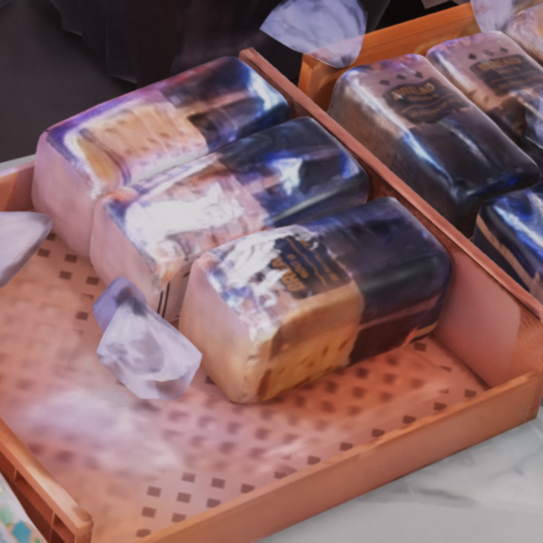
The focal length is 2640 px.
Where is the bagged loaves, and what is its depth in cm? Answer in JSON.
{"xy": [274, 308], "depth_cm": 239.7}
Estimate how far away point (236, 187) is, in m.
2.530
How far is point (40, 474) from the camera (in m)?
2.176
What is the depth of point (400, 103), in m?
2.657
